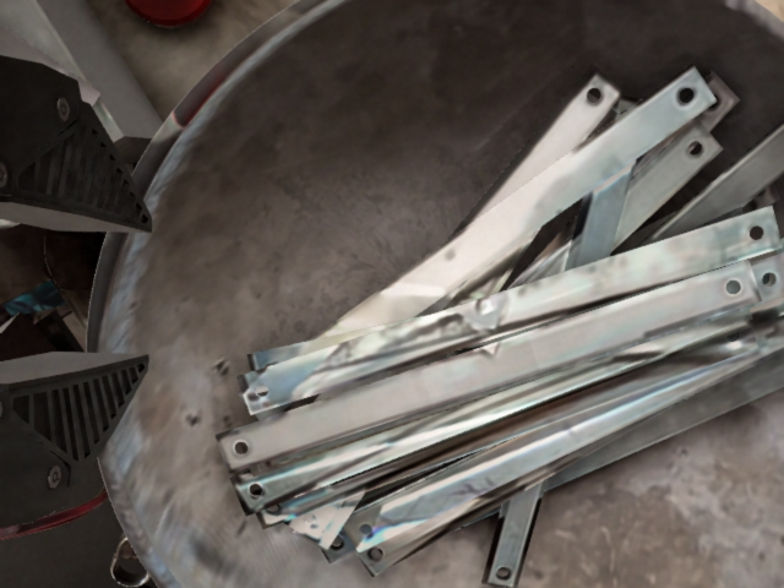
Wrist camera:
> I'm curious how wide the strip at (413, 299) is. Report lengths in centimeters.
1.9 cm.
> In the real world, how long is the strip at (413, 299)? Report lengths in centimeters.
17.6 cm.
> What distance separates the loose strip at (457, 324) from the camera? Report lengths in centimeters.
31.2 cm.
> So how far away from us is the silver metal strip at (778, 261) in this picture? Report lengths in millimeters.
301 mm.
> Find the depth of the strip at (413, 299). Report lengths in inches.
12.4 in.
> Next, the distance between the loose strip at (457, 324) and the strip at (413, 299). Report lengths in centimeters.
2.2 cm.
